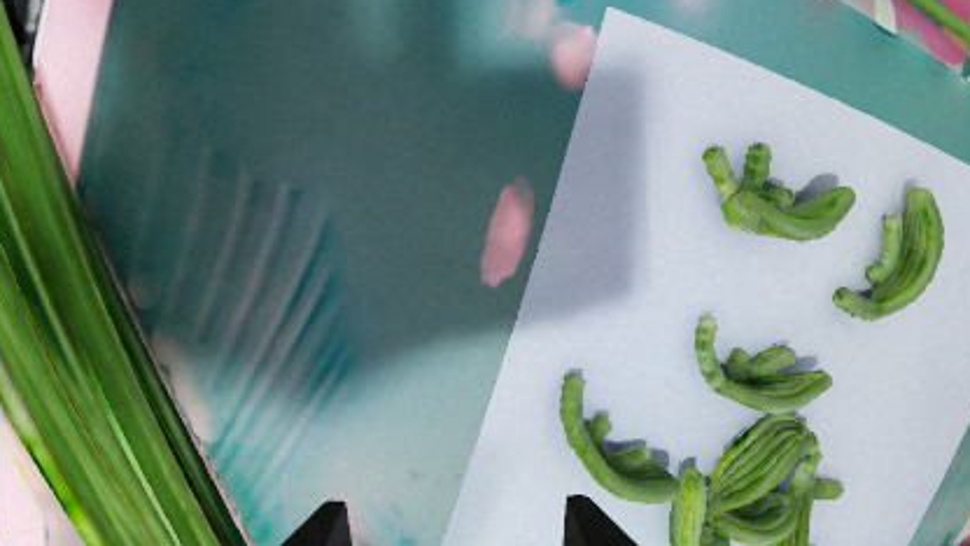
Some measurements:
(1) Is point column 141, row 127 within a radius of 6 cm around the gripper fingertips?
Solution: No
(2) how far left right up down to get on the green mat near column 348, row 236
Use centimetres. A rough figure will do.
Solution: 3 cm to the left, 0 cm up
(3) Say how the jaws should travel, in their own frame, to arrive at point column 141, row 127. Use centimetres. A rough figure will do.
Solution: 8 cm to the left, 4 cm up, 10 cm forward
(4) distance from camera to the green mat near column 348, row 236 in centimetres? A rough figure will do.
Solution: 21 cm
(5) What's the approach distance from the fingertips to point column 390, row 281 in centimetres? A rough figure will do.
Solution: 11 cm
